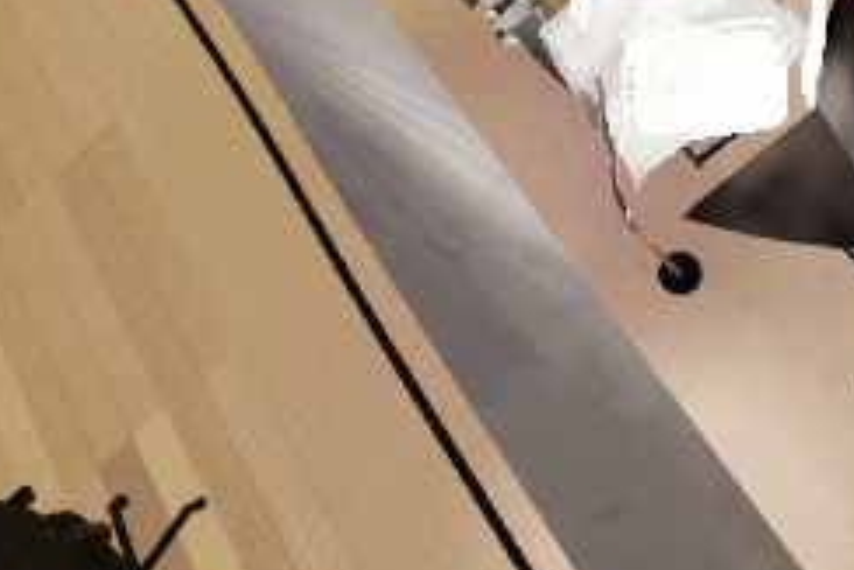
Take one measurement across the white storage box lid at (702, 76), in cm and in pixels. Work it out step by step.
Physical size ≈ 27.7 cm
Edge pixels: (696, 28), (711, 136)
Size in the image = √((711 - 696)² + (136 - 28)²) = 109 px
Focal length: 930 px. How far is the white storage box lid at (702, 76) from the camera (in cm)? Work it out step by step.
Distance from the camera = focal length × physical size / size in the image = 930 × 27.7 / 109 = 236.3 cm
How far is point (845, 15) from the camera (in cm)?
168.8
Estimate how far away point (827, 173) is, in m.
2.037
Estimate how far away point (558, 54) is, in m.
2.437
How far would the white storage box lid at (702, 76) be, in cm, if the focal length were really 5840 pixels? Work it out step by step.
Distance from the camera = focal length × physical size / size in the image = 5840 × 27.7 / 109 = 1484.1 cm
